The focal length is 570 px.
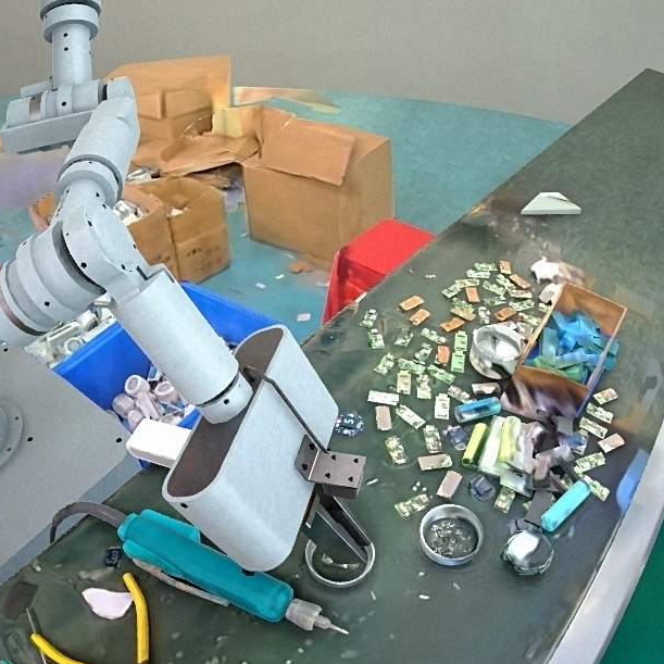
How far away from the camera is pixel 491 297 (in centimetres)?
76.2

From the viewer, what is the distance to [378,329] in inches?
27.80

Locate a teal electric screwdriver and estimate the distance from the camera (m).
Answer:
(166,552), 0.438 m

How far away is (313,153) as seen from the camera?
205.1 cm

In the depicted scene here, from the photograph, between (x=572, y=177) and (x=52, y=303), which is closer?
(x=52, y=303)

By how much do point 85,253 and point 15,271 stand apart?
5.2 cm

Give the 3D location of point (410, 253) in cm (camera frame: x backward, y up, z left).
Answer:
(-136.0, 18.7, -18.8)

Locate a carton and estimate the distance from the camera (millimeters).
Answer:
[333,178], 1885 millimeters

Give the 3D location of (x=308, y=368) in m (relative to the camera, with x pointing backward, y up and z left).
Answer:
(-0.417, -0.027, 0.017)

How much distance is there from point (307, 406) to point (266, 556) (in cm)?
11.2

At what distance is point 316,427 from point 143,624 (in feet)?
0.717

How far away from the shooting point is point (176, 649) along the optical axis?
40.1 centimetres

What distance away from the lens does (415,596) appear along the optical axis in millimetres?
445

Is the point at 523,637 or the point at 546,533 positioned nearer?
the point at 523,637

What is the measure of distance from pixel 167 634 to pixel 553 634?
0.323 meters

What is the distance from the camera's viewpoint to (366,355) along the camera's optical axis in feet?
2.198

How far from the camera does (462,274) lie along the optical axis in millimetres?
801

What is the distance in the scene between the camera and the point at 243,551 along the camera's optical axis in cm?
33.4

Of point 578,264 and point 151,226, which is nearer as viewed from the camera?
point 578,264
